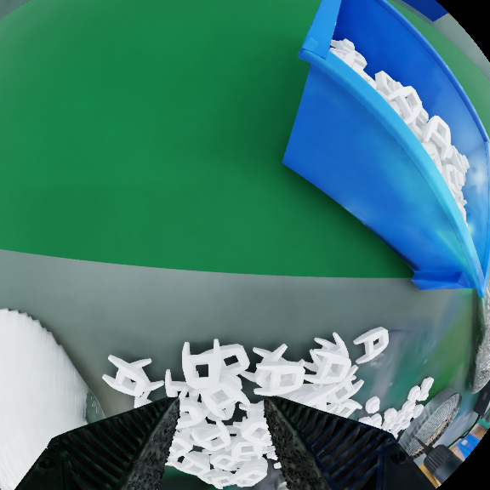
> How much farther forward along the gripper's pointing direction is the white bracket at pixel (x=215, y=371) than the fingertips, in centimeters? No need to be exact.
4cm more.
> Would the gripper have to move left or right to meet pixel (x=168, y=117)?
Left for pixel (x=168, y=117).
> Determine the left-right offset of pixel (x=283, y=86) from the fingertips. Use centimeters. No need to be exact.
Estimate: 5cm right.
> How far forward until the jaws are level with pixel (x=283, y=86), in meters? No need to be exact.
Still 0.06m.
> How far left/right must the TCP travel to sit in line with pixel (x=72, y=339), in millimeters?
About 109mm left, I think.
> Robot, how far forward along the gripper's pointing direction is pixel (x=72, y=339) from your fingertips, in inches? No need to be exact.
2in more.
